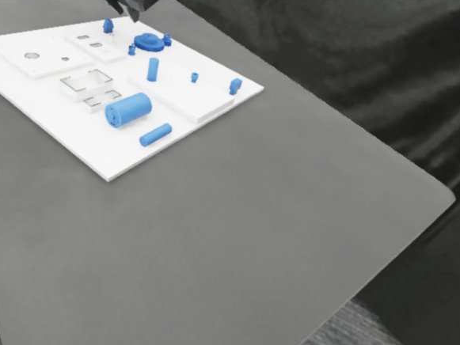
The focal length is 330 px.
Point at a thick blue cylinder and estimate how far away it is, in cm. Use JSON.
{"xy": [118, 113], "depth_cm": 43.6}
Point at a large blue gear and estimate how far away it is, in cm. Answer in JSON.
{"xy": [148, 45], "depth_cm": 67.1}
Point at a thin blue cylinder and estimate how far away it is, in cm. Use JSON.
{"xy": [151, 138], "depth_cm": 43.5}
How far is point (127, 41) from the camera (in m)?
0.69
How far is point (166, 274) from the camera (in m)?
0.31
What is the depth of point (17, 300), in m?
0.27
